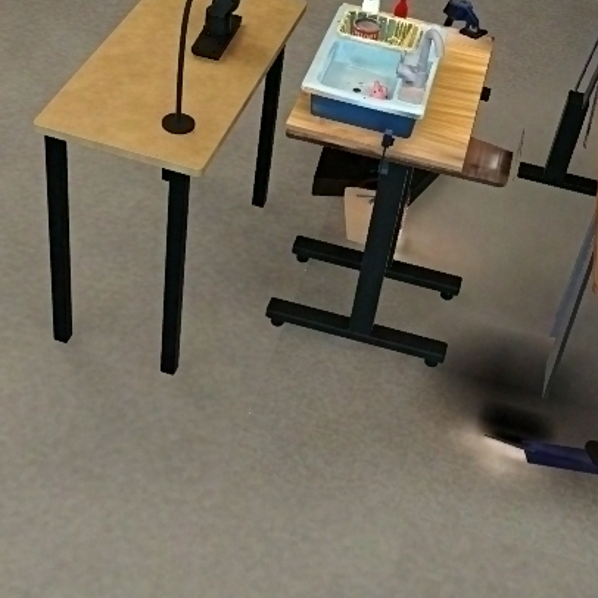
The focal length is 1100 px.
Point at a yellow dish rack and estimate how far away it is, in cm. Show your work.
Location: (414, 34)
Opposite edges: (341, 21), (417, 39)
Size in the image = √((417 - 341)² + (39 - 21)²) = 78 px
Real size ≈ 18.3 cm
Distance from the camera = focal length × real size / size in the image = 1100 × 18.3 / 78 = 258.1 cm
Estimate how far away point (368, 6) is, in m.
2.53
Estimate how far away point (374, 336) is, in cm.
285.0
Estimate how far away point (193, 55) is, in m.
2.60
